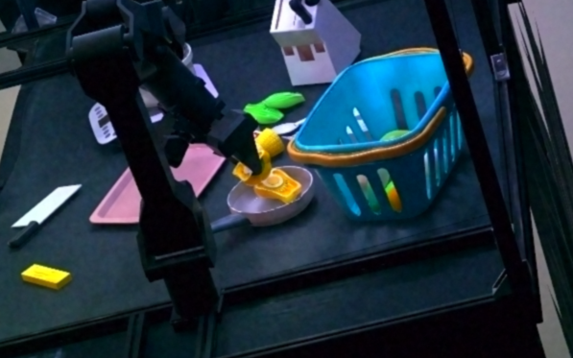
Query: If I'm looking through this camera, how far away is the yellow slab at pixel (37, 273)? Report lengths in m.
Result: 3.41
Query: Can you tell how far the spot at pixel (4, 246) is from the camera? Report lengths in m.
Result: 3.54
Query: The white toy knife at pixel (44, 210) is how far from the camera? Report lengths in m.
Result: 3.58
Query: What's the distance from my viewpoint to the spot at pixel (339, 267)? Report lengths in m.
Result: 3.17
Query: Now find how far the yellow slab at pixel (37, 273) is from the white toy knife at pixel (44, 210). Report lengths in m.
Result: 0.19
